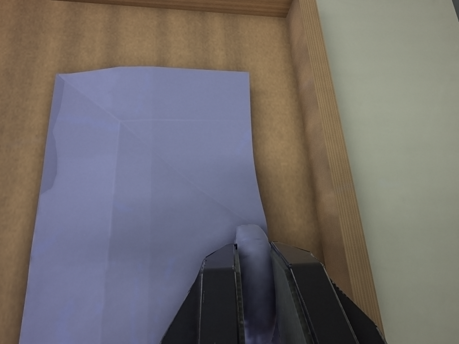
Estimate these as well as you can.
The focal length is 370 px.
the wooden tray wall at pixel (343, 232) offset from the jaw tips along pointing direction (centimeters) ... 1.1
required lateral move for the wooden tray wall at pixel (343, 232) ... right
